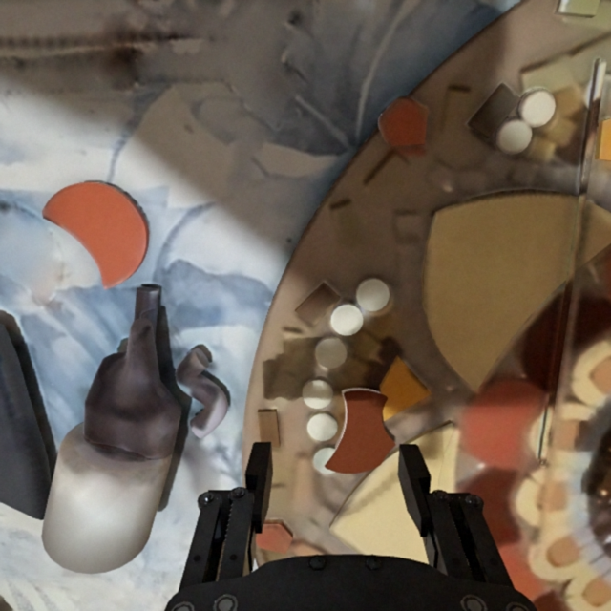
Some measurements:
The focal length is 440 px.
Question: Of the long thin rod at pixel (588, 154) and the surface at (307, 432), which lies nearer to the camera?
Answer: The long thin rod at pixel (588, 154).

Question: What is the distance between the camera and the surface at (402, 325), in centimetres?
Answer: 21.3 cm.

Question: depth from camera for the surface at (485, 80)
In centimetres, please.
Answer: 18.6 cm.

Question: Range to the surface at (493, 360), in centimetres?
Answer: 21.3 cm.

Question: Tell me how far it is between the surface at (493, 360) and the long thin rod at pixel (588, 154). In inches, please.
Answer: 3.9 in.

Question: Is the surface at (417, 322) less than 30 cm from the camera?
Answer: Yes.

